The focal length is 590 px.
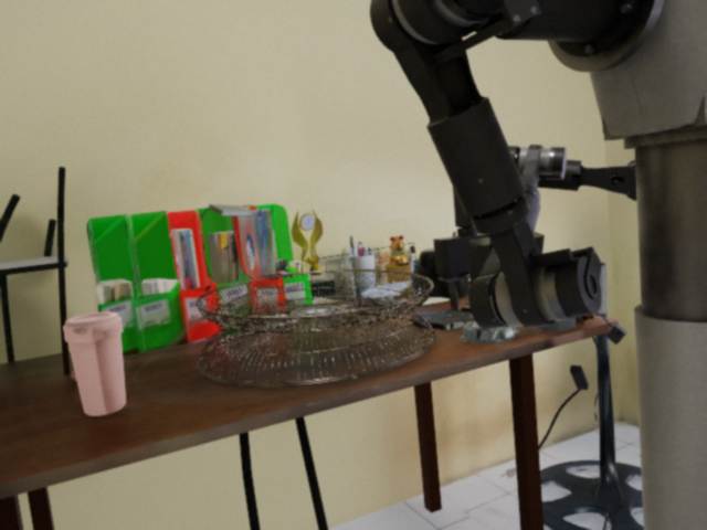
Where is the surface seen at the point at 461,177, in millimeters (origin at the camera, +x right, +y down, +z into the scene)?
(132, -108, 723)

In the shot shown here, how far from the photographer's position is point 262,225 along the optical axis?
1.473 meters

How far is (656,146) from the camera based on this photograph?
792mm

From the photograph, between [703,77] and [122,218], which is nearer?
[703,77]

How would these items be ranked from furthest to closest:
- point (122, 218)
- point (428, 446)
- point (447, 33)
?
point (428, 446) > point (122, 218) > point (447, 33)

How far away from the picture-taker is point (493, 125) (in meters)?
0.706

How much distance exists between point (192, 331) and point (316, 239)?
49.6 cm

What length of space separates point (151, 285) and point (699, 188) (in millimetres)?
1086

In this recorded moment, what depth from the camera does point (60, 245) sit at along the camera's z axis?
1.210 meters

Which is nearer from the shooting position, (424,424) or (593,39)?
(593,39)

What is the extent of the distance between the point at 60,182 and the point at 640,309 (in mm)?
1084

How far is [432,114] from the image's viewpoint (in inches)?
28.72

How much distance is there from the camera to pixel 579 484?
6.328ft

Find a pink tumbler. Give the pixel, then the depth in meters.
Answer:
[107, 375], 0.952 meters

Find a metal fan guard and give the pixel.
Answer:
(293, 311)

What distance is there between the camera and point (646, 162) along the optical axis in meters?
0.813

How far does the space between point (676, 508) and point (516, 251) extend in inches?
17.60

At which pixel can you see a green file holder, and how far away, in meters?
[158,316], 1.343 meters

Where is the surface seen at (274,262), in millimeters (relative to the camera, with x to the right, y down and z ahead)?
(-200, -7, 1497)

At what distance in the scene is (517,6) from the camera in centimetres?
56.5
